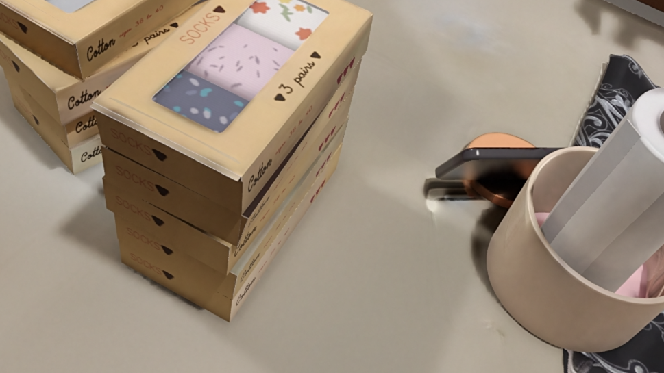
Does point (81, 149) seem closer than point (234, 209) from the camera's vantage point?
No

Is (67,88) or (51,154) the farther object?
(51,154)

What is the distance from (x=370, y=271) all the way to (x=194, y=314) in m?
0.142

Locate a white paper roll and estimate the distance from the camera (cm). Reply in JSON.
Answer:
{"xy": [622, 226], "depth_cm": 42.5}

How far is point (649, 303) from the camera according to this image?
46.0 cm

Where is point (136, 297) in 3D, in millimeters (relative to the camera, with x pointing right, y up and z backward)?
(-143, -81, -488)

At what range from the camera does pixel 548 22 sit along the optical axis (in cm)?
79.9

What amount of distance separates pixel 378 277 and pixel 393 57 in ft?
0.908

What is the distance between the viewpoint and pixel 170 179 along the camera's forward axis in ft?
1.263

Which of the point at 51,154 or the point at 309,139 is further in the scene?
the point at 51,154

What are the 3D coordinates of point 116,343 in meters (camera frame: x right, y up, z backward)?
(-0.149, -0.109, -0.464)

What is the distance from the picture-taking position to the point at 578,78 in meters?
0.741

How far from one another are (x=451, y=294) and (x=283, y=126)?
0.233 metres

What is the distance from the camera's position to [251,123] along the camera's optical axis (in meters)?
0.374

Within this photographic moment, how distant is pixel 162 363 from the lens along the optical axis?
462 mm

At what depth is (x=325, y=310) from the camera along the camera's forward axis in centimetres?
50.7

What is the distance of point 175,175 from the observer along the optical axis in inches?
14.85

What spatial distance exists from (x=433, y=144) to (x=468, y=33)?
19.1 cm
